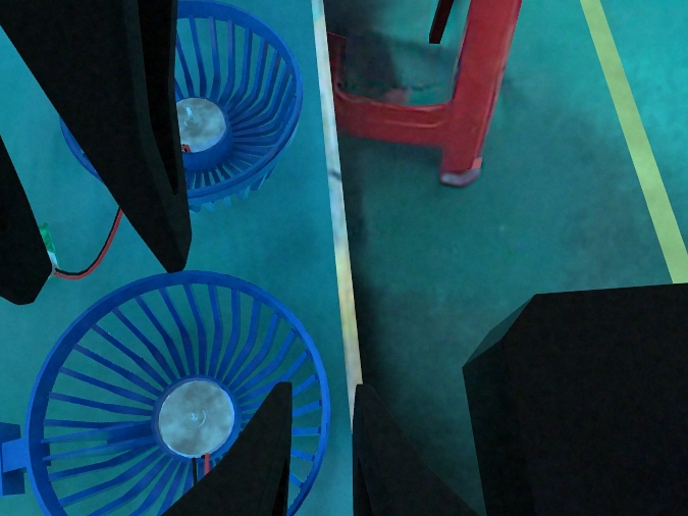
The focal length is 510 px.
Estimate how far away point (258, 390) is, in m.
0.177
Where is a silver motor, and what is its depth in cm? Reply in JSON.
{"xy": [188, 416], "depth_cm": 15.3}
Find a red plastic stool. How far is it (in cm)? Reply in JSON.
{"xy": [438, 127], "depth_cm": 94.5}
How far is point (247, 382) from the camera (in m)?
0.177
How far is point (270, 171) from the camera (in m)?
0.195
